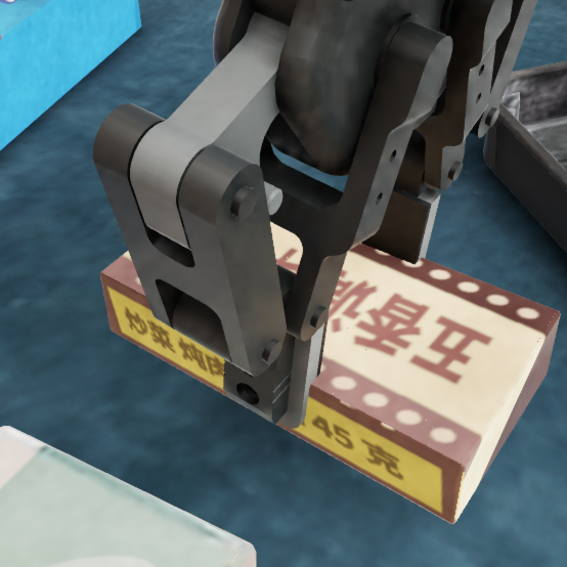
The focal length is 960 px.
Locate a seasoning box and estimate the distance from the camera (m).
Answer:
[397,346], 0.230 m

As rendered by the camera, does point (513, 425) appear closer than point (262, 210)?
No

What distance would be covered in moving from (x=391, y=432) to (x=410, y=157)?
0.068m

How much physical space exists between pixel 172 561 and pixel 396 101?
0.404 ft

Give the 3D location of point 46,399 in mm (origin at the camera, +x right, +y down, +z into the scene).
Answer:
(-79, 39, 320)

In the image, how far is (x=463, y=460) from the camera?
205 millimetres

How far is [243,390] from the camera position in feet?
0.737

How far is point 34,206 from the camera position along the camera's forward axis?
0.398 m

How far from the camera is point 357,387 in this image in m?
0.221

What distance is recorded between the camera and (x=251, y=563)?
0.229 metres

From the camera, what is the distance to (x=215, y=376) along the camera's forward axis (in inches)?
9.65

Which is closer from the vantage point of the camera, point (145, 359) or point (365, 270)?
point (365, 270)

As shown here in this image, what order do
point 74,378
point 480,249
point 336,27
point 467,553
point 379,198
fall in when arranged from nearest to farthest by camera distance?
point 336,27 < point 379,198 < point 467,553 < point 74,378 < point 480,249

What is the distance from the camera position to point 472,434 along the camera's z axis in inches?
8.27

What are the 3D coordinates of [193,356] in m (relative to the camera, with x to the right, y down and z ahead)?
(-0.023, 0.019, 0.246)

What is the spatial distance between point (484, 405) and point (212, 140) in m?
0.103

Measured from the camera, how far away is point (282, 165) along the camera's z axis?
0.198 meters

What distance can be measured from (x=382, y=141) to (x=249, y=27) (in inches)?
1.29
